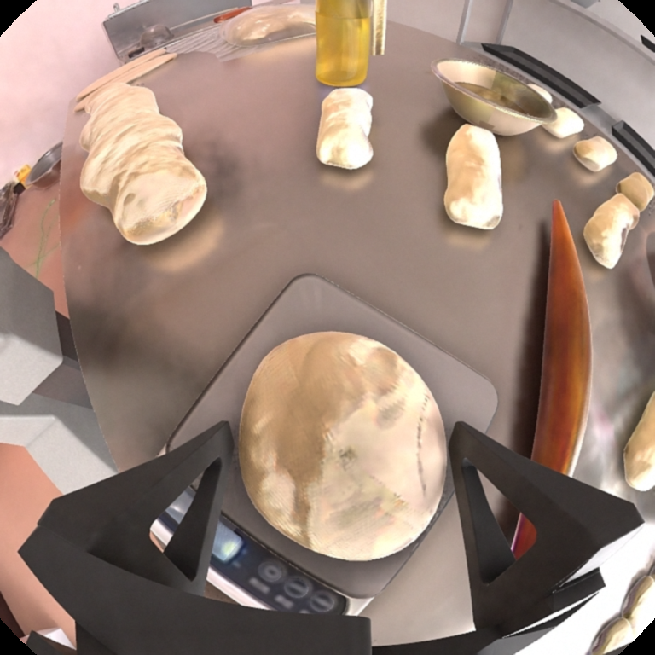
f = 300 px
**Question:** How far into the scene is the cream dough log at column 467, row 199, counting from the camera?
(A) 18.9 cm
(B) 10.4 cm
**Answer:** (A) 18.9 cm

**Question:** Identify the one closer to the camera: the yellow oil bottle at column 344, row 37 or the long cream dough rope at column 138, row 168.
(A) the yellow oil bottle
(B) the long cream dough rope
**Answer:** (B) the long cream dough rope

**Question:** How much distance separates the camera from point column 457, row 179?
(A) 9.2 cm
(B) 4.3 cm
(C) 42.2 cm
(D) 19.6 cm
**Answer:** (D) 19.6 cm

